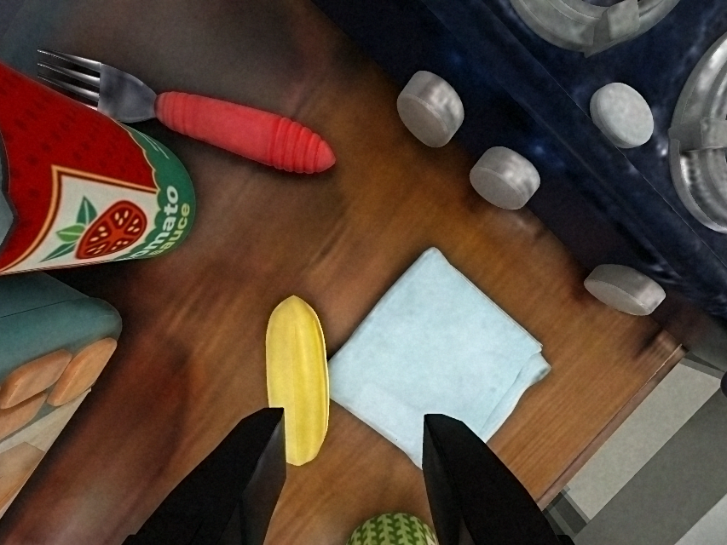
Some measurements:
pointing at the red fork at pixel 291,147: required horizontal and vertical move
Left by 2.9 cm / up by 10.7 cm
What left-right shift would put the TCP in line with the red tomato can at pixel 123,190?
Left by 7.9 cm
What's the approach distance from the fingertips to the red tomato can at pixel 123,190?
Roughly 1.4 cm
The yellow toy corn cob at pixel 290,341 is to the right of the end effector, true? Return a boolean.
False
Find the gripper displacement, left-right and up-down in the camera view, that aligns it with the blue cloth at pixel 479,346.
Right by 7.1 cm / up by 0.3 cm
Along the hand's own axes, what displacement gets it to the surface at 109,295?
Left by 13.1 cm / up by 3.5 cm / forward by 5.4 cm
